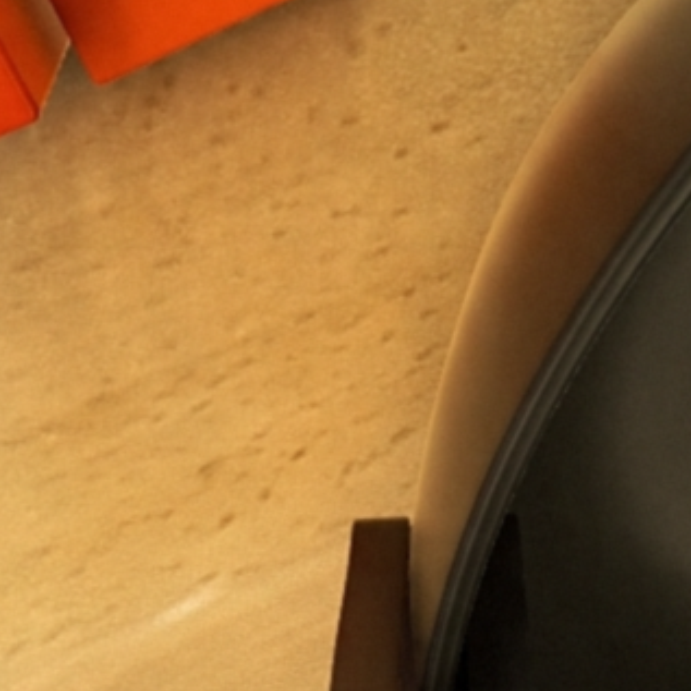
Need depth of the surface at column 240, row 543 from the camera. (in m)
0.192 metres.

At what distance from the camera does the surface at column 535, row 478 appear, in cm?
14.6 centimetres.

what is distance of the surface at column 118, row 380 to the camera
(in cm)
17.5 centimetres.

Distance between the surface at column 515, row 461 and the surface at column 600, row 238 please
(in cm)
1.6 centimetres.

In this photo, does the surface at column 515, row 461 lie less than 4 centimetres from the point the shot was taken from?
No.

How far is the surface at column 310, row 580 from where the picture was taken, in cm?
19.7 centimetres.

